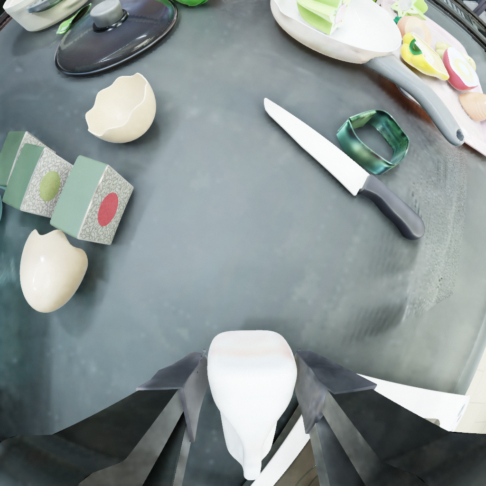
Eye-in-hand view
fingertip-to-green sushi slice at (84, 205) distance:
9.8 cm.
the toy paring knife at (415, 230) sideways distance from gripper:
Right: 10.9 cm.
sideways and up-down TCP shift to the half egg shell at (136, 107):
Left: 5.6 cm, up: 10.9 cm.
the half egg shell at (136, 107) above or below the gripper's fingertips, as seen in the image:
Above.
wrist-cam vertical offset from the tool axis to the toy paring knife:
Up: 4.4 cm.
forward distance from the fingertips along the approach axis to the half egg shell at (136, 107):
3.7 cm.
